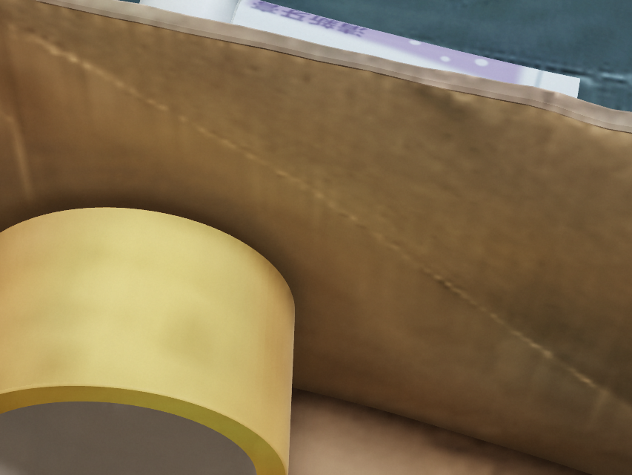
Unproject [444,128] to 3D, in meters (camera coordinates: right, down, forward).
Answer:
(0.028, -0.024, 0.277)

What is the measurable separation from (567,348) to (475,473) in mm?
65

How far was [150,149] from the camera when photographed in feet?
1.022

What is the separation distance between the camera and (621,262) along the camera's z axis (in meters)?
0.296

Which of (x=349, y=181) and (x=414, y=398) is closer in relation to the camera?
(x=349, y=181)

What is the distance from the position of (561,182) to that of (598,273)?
0.108 ft

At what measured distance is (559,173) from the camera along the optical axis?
279mm

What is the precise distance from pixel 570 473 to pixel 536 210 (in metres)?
0.119

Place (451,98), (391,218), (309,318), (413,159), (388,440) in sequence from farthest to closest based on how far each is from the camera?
(388,440)
(309,318)
(391,218)
(413,159)
(451,98)

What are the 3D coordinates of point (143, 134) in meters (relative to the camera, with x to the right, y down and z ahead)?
(-0.042, -0.025, 0.307)

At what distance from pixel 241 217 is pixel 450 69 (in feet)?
0.505

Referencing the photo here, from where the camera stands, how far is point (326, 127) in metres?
0.288

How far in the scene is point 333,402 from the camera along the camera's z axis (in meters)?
0.388

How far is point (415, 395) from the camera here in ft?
1.228

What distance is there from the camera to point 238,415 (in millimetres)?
297

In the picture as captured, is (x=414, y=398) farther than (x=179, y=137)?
Yes

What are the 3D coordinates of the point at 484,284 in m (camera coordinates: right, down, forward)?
(0.043, 0.012, 0.321)

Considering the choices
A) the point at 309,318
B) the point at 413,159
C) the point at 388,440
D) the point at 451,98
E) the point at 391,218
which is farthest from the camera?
the point at 388,440

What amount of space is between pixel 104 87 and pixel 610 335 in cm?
14.1

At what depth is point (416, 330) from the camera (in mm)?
348

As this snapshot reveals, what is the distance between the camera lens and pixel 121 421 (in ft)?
1.219

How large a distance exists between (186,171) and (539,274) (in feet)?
0.302

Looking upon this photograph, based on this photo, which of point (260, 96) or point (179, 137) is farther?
point (179, 137)
